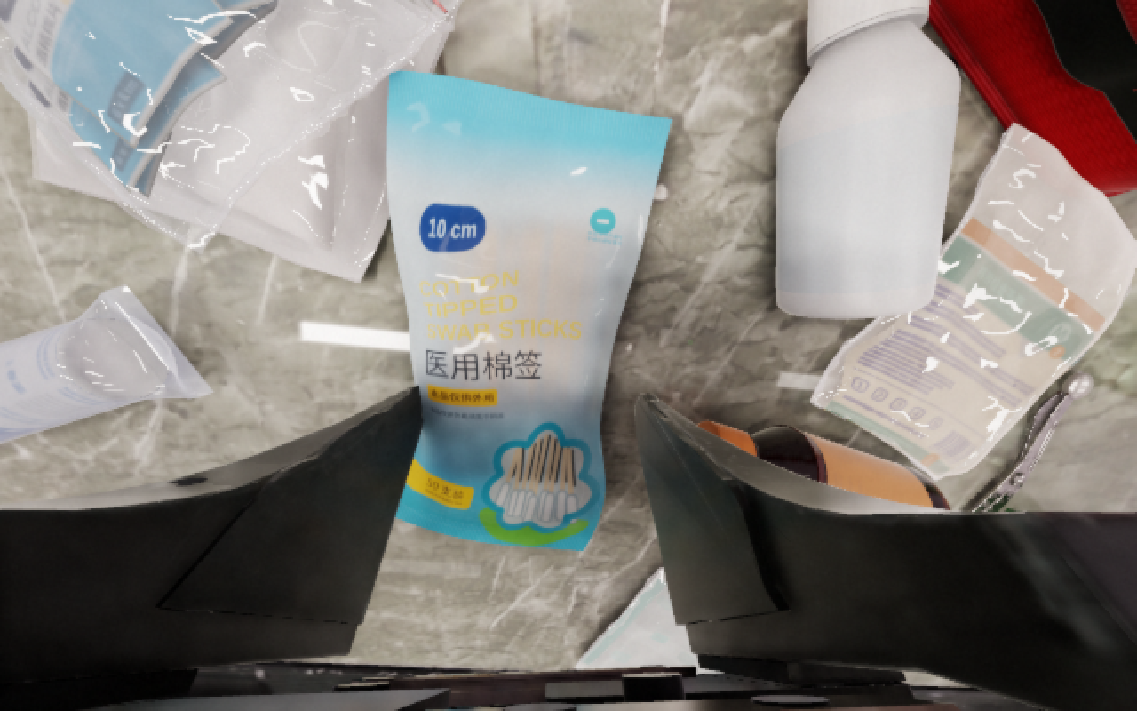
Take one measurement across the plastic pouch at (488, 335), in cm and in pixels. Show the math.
Real size ≈ 17.5 cm
Opposite edges: (453, 536), (531, 94)
Apparent size = sqrt((531 - 453)^2 + (536 - 94)^2) = 449 px
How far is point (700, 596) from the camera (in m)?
0.087
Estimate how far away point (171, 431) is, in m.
0.157
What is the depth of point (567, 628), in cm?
19.9
